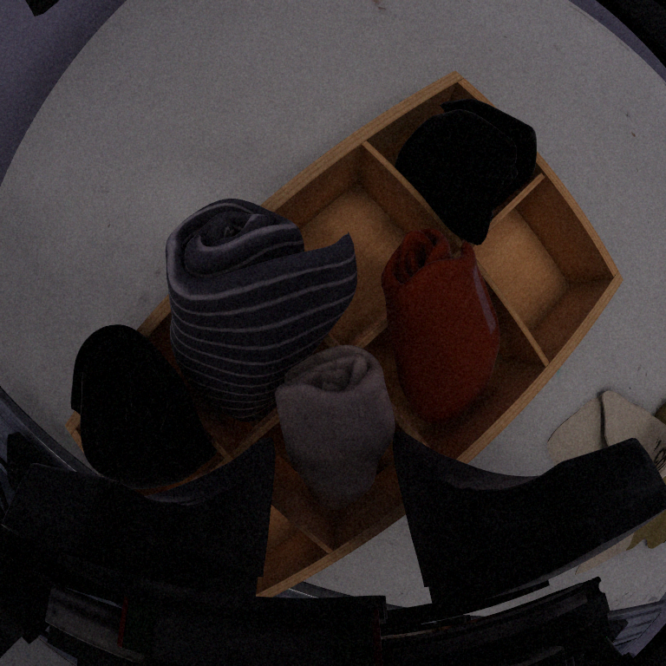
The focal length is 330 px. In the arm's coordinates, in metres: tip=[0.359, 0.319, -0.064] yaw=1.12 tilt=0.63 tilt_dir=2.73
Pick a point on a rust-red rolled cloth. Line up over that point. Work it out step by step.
Rust-red rolled cloth: pixel (424, 310)
Going straight down, the gripper lands at: (331, 430)
Error right in the image ≈ 0.035 m
Error up in the image ≈ 0.051 m
Image right, in the arm's axes = (cos(yaw), sin(yaw)) = (cos(1.12), sin(1.12)) = (0.436, 0.900)
Image up, in the arm's axes = (-sin(yaw), cos(yaw)) = (-0.900, 0.436)
Move = error right · image right + error up · image up = 0.035 · (0.436, 0.900) + 0.051 · (-0.900, 0.436) = (-0.031, 0.054) m
Goal = tip + move = (0.359, 0.319) + (-0.031, 0.054) = (0.328, 0.373) m
Distance to move = √((-0.031)² + 0.054²) = 0.062 m
Lined up to begin with (within 0.02 m)? 0.062 ≥ 0.02, so no
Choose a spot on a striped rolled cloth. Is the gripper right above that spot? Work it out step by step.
Striped rolled cloth: pixel (230, 353)
Going straight down, the gripper lands at: (331, 430)
Error right in the image ≈ -0.035 m
Error up in the image ≈ 0.040 m
Image right, in the arm's axes = (cos(yaw), sin(yaw)) = (cos(1.12), sin(1.12)) = (0.436, 0.900)
Image up, in the arm's axes = (-sin(yaw), cos(yaw)) = (-0.900, 0.436)
Move = error right · image right + error up · image up = -0.035 · (0.436, 0.900) + 0.040 · (-0.900, 0.436) = (-0.051, -0.014) m
Goal = tip + move = (0.359, 0.319) + (-0.051, -0.014) = (0.308, 0.305) m
Distance to move = √((-0.051)² + (-0.014)²) = 0.053 m
Lined up (within 0.02 m)? 0.053 ≥ 0.02, so no
